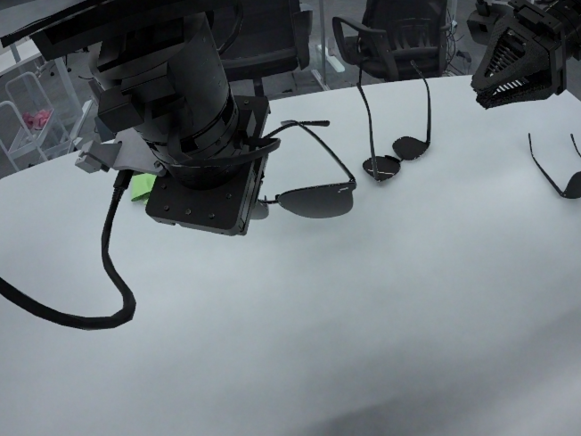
The black sunglasses at <576, 185> appears at a camera distance of 43.4 cm.
Point <265, 294> appears at a camera distance of 41.3 cm.
Point <413, 115> appears at a camera distance of 63.2 cm.
